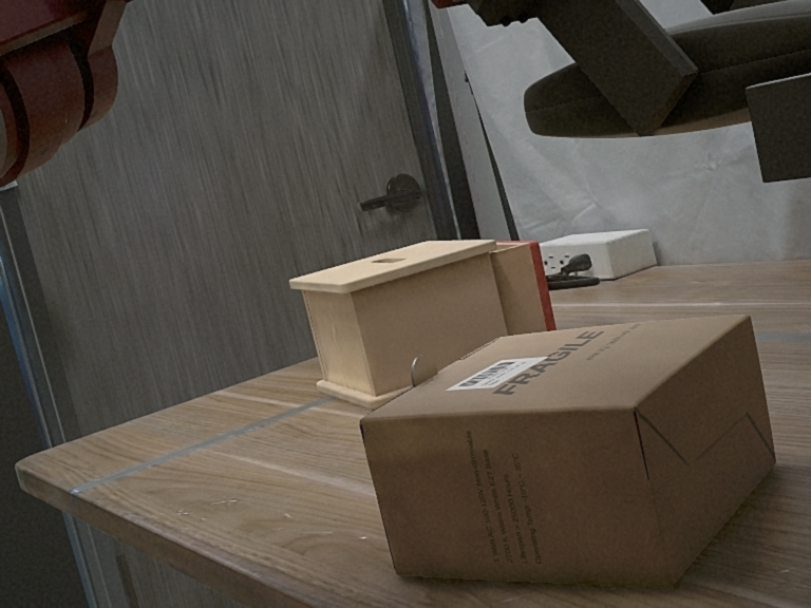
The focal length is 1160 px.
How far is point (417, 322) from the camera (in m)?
0.994
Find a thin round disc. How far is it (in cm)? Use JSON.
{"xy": [429, 368], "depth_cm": 63.3}
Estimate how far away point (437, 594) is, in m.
0.563
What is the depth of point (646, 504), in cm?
50.2
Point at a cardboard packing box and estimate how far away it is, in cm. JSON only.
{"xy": [620, 455], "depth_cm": 50.4}
